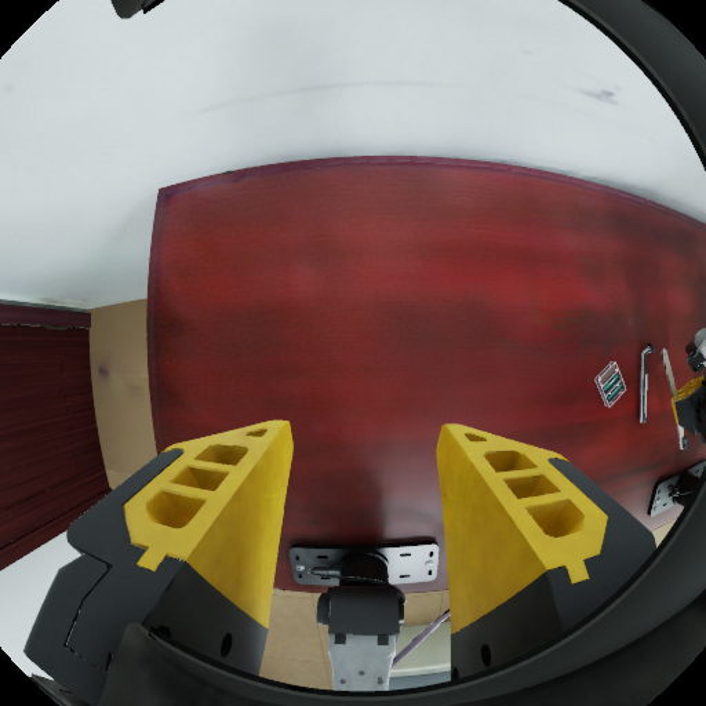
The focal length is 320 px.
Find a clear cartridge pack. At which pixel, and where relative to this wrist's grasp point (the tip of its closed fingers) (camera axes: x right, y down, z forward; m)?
(601, 381), offset (0.345, 0.014, 0.250)

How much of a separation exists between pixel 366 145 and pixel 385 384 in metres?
0.302

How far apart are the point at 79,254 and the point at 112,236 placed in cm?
15.7

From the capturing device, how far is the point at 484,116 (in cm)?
26.9

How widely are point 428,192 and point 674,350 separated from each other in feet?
1.621

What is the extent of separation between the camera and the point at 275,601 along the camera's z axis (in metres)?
1.159

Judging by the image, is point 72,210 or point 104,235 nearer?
point 72,210

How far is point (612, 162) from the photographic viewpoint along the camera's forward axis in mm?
295

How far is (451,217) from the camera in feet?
1.160

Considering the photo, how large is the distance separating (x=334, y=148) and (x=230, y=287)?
223 mm

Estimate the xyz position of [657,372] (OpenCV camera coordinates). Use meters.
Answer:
(0.489, 0.032, 0.341)

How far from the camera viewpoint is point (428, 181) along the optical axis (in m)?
0.354

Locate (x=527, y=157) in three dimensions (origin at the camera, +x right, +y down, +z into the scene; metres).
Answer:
(0.248, -0.277, 0.342)

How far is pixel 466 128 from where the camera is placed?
11.75 inches

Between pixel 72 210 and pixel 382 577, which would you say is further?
pixel 72 210

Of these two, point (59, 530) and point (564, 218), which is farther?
point (59, 530)

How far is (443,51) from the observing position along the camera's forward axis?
0.180 m

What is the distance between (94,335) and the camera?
1.169 metres
